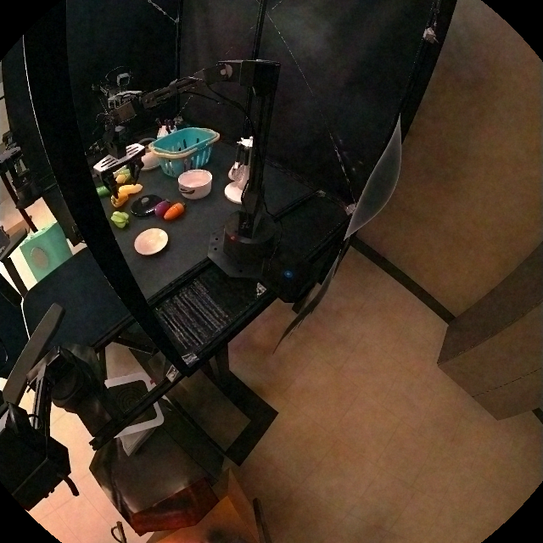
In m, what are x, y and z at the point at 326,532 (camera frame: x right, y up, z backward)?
(0.277, -1.321, -0.641)

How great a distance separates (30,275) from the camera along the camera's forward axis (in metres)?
1.180

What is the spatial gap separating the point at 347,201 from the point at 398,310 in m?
1.091

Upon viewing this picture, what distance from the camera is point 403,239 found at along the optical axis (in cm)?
148.4

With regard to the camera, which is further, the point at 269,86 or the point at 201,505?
the point at 201,505

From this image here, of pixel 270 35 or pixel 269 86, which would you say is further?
pixel 270 35

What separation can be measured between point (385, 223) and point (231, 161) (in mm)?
1156

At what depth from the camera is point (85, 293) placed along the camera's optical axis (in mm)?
753

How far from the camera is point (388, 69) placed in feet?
1.437

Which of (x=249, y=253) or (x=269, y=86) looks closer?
(x=269, y=86)

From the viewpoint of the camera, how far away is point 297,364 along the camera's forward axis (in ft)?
3.993

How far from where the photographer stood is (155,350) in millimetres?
1080

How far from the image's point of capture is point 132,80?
0.791 meters

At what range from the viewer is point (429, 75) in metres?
0.373

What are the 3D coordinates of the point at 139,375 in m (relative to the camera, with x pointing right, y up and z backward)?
(-0.356, -0.280, -0.526)

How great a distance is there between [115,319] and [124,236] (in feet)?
1.091

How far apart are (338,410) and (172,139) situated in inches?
59.53
